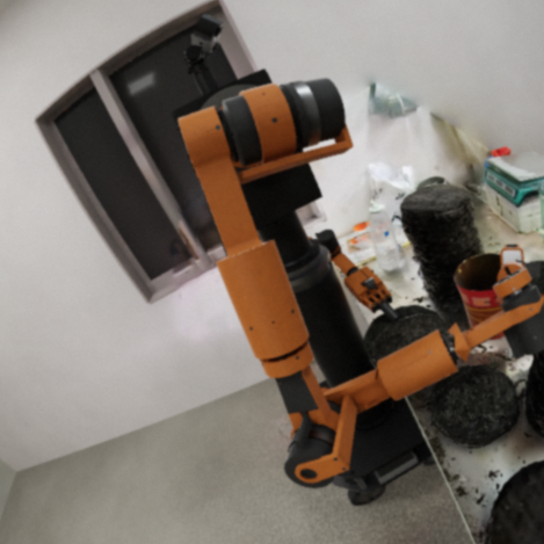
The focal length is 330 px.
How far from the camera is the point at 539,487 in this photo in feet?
0.939

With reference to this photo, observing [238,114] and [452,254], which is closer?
[238,114]

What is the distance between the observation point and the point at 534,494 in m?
0.284

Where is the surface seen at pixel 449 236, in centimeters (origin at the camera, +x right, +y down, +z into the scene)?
(45.7, -10.6, 77.7)

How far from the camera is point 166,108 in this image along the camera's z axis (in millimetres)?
1437

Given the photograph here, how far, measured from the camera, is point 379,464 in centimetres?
85.7

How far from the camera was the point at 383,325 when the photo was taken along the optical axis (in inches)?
32.51

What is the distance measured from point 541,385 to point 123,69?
1.938 m

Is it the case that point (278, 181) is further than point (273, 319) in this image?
Yes

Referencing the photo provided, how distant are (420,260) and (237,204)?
2.493ft

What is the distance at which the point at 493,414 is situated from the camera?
546mm

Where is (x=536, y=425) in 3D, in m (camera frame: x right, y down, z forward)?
(0.542, 0.300, 0.472)

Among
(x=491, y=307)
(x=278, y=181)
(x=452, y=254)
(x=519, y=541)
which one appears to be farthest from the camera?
(x=452, y=254)

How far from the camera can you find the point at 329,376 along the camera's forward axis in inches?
35.79

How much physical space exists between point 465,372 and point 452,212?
1.322 ft

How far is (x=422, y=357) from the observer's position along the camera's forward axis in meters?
0.354

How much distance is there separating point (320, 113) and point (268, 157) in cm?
7.0
